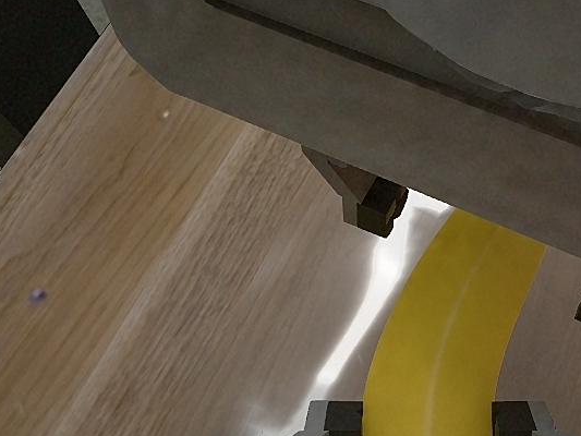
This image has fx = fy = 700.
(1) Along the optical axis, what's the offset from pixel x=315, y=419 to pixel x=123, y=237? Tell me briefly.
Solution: By about 20.4 cm.
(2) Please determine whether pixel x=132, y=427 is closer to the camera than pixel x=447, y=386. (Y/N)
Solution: N
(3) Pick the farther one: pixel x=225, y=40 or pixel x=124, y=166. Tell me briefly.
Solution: Farther: pixel x=124, y=166
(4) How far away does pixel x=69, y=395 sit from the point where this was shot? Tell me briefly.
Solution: Somewhere near 35.2 cm.
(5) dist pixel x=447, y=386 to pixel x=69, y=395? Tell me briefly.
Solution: 23.3 cm
